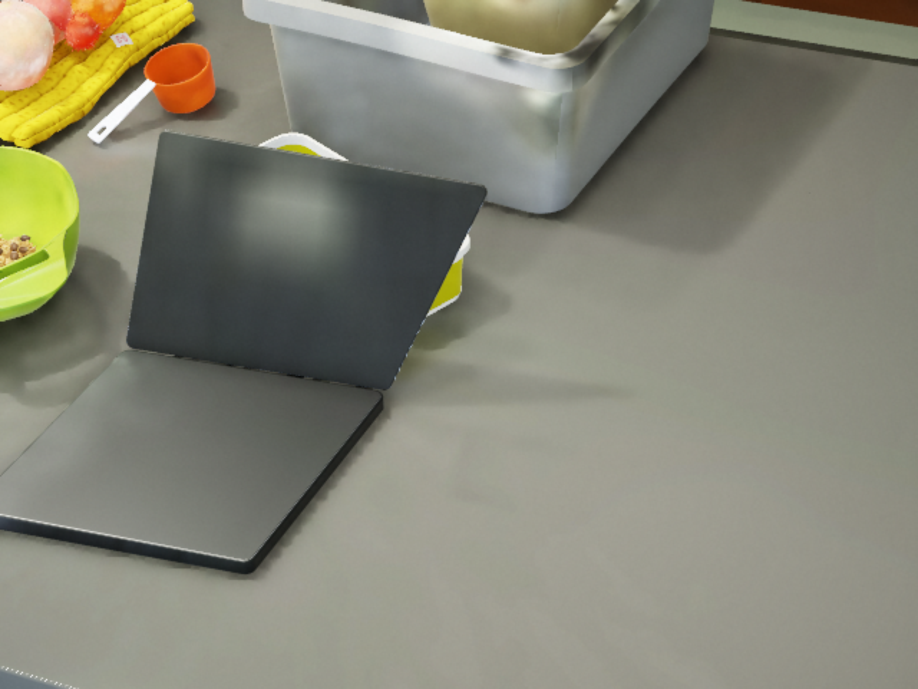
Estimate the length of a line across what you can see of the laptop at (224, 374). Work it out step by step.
Actual span ≈ 32.7 cm
Edges: (141, 555), (326, 157)
Span in pixels = √((326 - 141)² + (555 - 157)²) = 439 px
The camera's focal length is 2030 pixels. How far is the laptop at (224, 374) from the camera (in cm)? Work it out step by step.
Distance = focal length · actual span / span in pixels = 2030 · 32.7 / 439 = 151.2 cm
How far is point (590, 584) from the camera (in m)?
1.388
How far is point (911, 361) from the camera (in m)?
1.568
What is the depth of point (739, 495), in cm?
145.3
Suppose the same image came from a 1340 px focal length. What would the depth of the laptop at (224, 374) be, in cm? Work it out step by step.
Distance = focal length · actual span / span in pixels = 1340 · 32.7 / 439 = 99.8 cm
